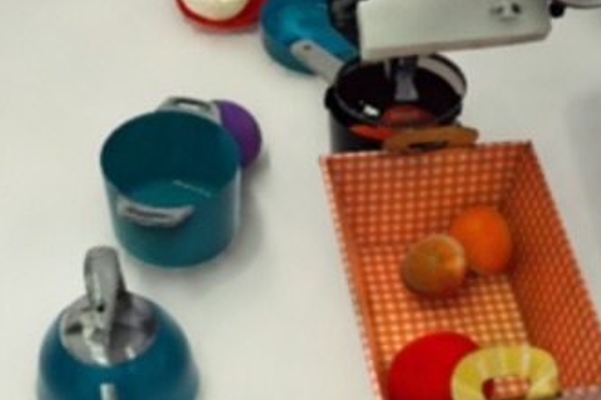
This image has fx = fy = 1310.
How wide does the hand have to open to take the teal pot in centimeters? 11.0 cm
